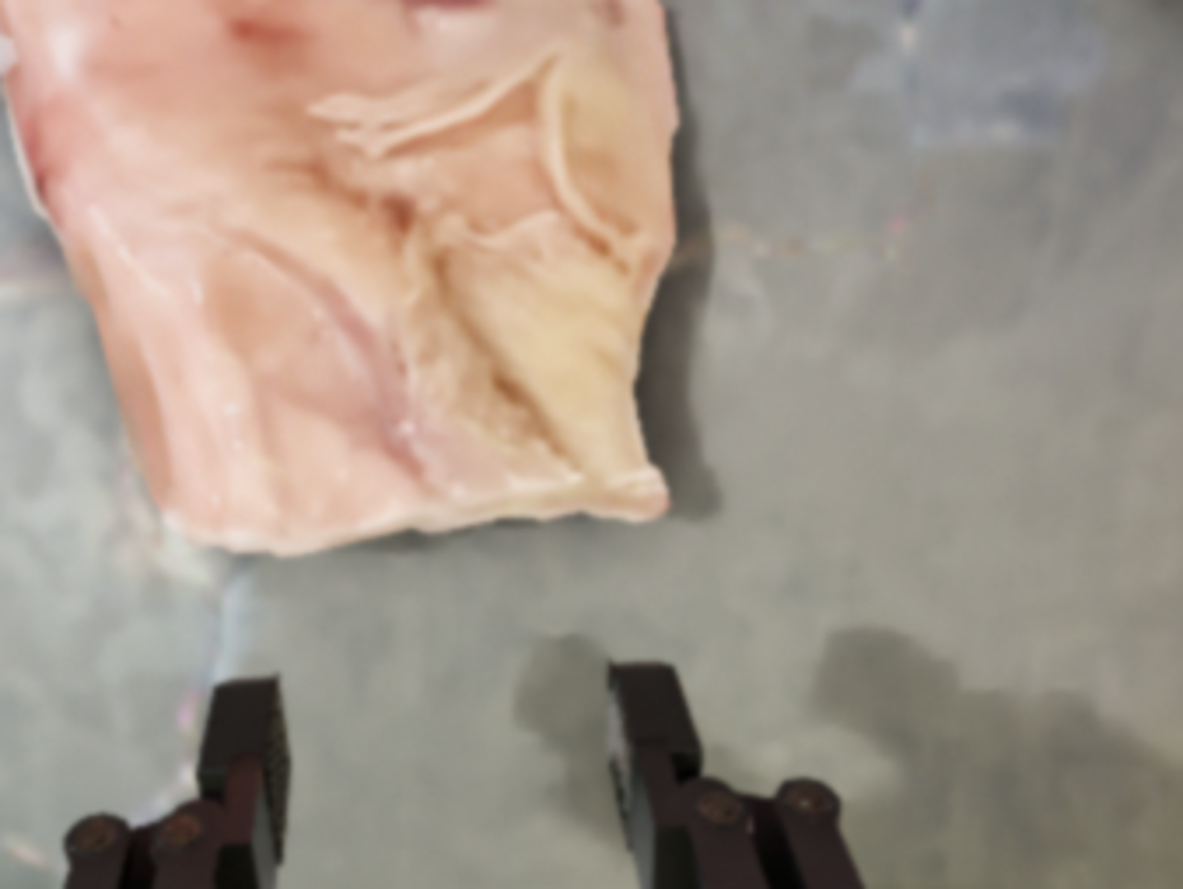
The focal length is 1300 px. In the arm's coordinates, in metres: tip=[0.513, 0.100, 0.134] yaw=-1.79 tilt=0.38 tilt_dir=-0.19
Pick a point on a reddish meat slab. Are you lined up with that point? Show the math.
Reddish meat slab: at (418, 110)
Spot straight below the gripper: (440, 600)
Offset right in the picture ≈ 0.000 m
Offset up in the picture ≈ 0.084 m
Picture right, in the arm's axes = (cos(yaw), sin(yaw)) = (cos(-1.79), sin(-1.79)) = (-0.217, -0.976)
Picture up, in the arm's axes = (-sin(yaw), cos(yaw)) = (0.976, -0.217)
Move = offset right × picture right + offset up × picture up = 0.000 × (-0.217, -0.976) + 0.084 × (0.976, -0.217) = (0.082, -0.018) m
Target = tip + move = (0.513, 0.100) + (0.082, -0.018) = (0.595, 0.082) m
Length of the move = √(0.082² + (-0.018)²) = 0.084 m
Lined up (within 0.02 m)? 0.084 ≥ 0.02, so no
